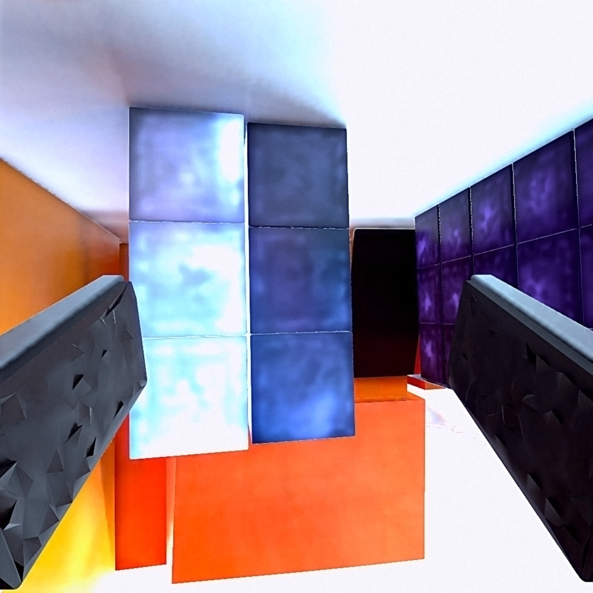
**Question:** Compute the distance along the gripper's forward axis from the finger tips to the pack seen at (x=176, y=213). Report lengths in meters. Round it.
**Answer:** 0.08 m

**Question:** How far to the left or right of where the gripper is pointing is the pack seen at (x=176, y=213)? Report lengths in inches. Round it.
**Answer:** left by 2 in

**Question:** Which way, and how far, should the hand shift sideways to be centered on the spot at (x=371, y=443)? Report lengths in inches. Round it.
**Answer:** right by 3 in

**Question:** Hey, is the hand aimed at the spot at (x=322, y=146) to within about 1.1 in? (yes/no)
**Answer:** no

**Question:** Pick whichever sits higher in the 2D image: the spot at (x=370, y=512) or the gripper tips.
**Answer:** the gripper tips

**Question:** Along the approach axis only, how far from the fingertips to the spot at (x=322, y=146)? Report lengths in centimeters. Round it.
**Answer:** 10 cm

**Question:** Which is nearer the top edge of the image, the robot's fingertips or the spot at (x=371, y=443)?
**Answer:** the robot's fingertips

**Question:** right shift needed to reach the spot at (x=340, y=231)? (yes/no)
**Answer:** yes

